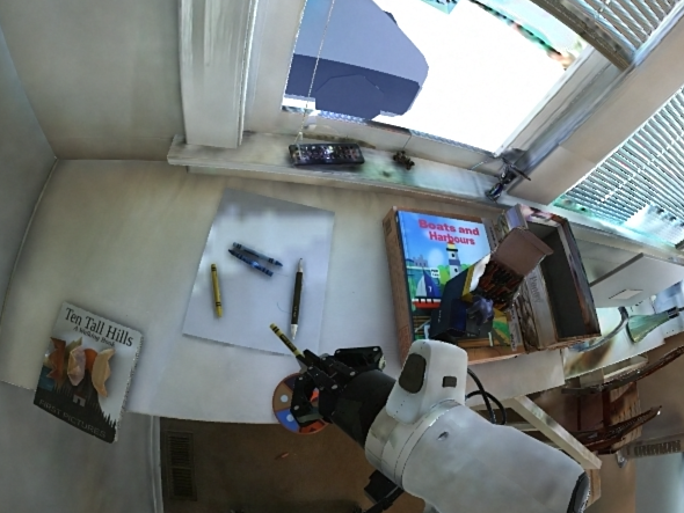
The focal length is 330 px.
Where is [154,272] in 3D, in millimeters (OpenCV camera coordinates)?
(-310, 27, 483)

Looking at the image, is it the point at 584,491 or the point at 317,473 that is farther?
the point at 317,473

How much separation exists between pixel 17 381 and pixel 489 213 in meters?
1.049

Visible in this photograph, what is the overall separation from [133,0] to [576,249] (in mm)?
955

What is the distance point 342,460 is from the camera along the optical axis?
1.363 m

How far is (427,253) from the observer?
1.861ft

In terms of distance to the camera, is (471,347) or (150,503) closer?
(471,347)

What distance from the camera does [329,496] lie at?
126.6cm

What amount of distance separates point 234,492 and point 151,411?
116.1cm

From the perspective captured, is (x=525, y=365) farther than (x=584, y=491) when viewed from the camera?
Yes

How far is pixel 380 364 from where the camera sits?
0.361 m

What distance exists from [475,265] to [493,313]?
9.0 cm

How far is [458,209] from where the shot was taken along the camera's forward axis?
72.8cm

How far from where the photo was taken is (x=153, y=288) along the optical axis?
0.472m

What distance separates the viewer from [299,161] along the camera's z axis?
1.776 ft

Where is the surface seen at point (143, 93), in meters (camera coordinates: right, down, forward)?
(-0.326, -0.267, 0.423)

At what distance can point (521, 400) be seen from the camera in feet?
2.214
